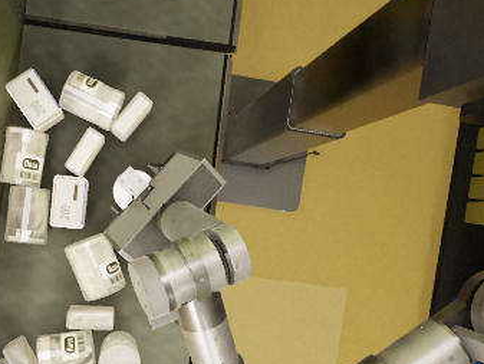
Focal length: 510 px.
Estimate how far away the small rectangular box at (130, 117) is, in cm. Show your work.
Actual span ≈ 7.5 cm
Opposite edges: (116, 135), (147, 97)
Span in the image = √((147 - 116)² + (135 - 97)²) = 49 px
Depth = focal length × actual span / span in the image = 510 × 7.5 / 49 = 78.1 cm
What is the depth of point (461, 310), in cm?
60.5
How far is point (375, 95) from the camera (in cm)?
90.9
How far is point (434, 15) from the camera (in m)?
0.678
